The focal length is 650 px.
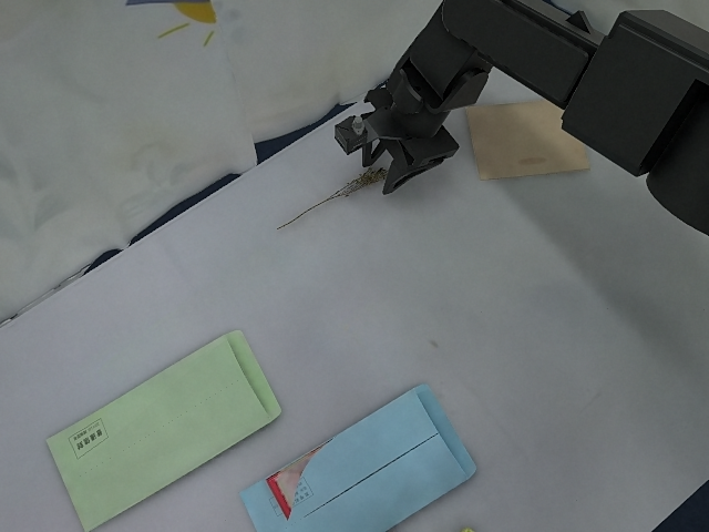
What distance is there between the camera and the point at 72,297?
0.755 m

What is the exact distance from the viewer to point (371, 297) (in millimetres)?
757

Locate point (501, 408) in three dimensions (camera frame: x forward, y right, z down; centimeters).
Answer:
(71.4, 16.2, 15.7)

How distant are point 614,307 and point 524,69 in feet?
1.104

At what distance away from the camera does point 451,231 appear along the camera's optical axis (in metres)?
0.786

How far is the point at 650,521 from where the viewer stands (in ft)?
2.214

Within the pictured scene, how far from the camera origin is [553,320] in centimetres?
74.8

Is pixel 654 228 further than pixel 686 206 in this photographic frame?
Yes

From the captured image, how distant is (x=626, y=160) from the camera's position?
505 millimetres

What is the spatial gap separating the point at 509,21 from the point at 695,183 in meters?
0.204

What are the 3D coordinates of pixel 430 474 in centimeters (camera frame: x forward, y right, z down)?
(66.8, 7.8, 21.5)

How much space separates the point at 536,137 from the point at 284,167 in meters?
0.324

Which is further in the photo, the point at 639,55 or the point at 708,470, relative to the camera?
the point at 708,470

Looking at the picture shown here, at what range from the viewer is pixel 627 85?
1.607 ft

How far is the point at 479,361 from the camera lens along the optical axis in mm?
731

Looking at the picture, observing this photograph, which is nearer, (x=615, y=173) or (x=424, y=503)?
(x=424, y=503)

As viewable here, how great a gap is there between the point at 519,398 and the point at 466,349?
77 mm
